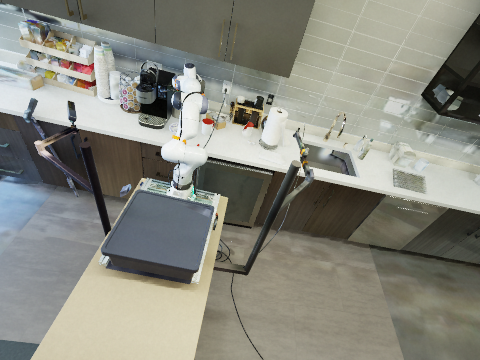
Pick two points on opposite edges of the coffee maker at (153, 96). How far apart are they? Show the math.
Physical size ≈ 37.2 cm
Edges: (152, 114), (157, 67)
Apparent size = √((157 - 152)² + (114 - 67)²) = 47 px
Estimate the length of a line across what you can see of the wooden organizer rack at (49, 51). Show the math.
Physical size ≈ 43.1 cm
Edges: (50, 84), (65, 33)
Apparent size = √((65 - 50)² + (84 - 33)²) = 53 px
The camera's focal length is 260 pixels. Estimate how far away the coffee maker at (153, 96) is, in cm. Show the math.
Distance = focal length · physical size / apparent size = 260 · 37.2 / 47 = 205.8 cm
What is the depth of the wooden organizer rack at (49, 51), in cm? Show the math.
Distance = focal length · physical size / apparent size = 260 · 43.1 / 53 = 211.4 cm
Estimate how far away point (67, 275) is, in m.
1.972
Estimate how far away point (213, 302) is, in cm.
208.5
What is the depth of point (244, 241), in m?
2.550
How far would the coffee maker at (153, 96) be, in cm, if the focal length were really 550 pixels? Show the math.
Distance = focal length · physical size / apparent size = 550 · 37.2 / 47 = 435.3 cm
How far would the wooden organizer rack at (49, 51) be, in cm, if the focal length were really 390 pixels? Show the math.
Distance = focal length · physical size / apparent size = 390 · 43.1 / 53 = 317.2 cm
